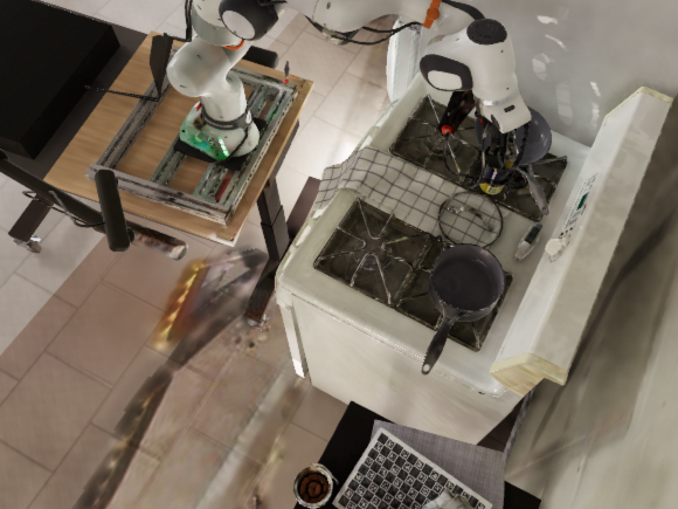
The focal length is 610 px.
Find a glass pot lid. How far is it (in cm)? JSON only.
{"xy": [470, 210], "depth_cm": 152.0}
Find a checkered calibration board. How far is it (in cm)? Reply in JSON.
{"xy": [403, 489], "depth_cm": 137.6}
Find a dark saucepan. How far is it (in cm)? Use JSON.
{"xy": [459, 291], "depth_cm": 143.0}
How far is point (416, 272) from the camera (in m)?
1.486
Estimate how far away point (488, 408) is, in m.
1.459
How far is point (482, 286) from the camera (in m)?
1.442
